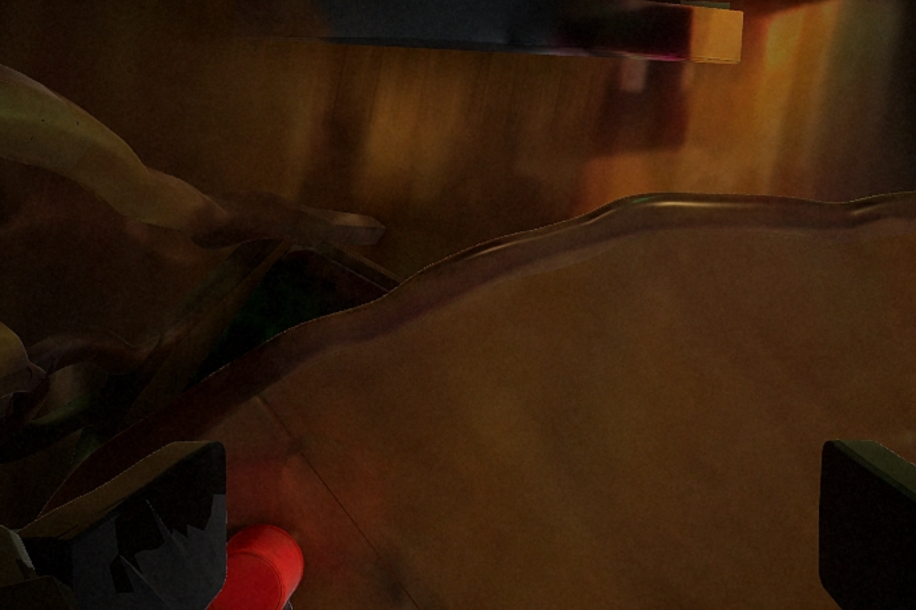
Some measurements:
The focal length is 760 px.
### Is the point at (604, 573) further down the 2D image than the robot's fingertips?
Yes

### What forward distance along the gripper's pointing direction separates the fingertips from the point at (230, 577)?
303 mm

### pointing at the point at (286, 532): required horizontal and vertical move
Left by 140 mm, then down by 144 mm

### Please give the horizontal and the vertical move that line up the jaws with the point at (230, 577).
Left by 162 mm, then down by 157 mm

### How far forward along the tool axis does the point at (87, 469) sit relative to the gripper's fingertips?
340 mm

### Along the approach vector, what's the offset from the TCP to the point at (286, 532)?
338 mm

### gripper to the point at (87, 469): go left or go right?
Left

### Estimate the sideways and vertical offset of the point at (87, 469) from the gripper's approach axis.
Left by 263 mm, then down by 105 mm

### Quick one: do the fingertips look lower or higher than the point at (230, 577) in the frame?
Higher

